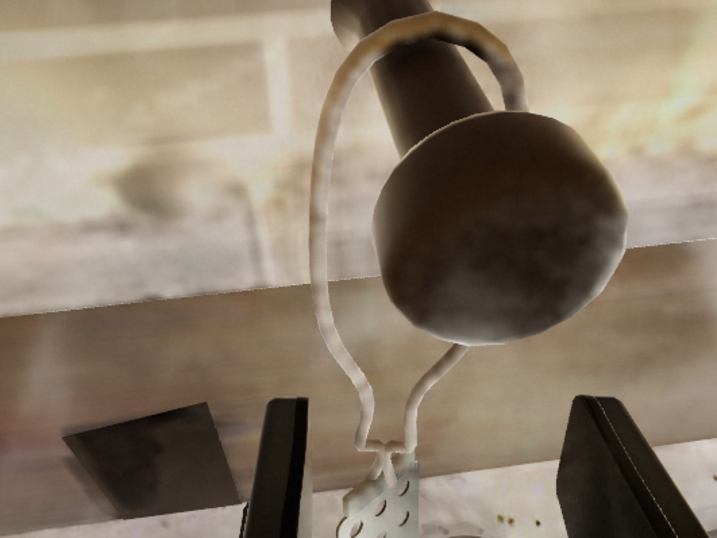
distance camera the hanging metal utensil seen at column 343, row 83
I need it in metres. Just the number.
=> 0.06
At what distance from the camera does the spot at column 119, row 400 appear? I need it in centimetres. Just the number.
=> 16
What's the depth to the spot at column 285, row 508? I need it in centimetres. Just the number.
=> 7
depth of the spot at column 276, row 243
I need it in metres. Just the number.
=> 0.10
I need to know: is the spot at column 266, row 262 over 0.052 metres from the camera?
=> yes
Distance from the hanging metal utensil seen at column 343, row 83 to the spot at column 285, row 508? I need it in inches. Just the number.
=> 2
